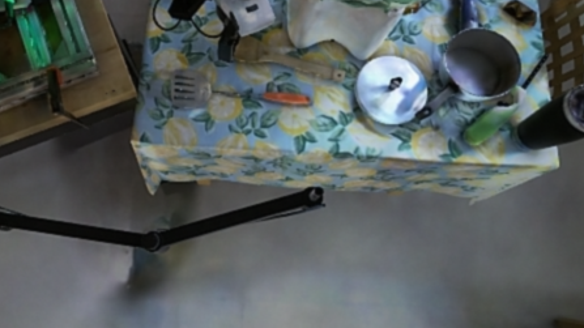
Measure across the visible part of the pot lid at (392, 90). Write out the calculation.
Real span: about 15.5 cm
Edges: (354, 90), (427, 90)
Apparent span = 427 - 354 = 73 px
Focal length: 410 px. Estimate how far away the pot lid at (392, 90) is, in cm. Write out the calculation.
Distance from the camera = focal length * real span / apparent span = 410 * 15.5 / 73 = 87.1 cm
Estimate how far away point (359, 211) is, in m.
1.597
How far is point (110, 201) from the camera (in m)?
1.582
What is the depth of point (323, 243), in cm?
156.3
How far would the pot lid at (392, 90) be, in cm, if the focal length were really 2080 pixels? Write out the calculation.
Distance from the camera = focal length * real span / apparent span = 2080 * 15.5 / 73 = 441.6 cm
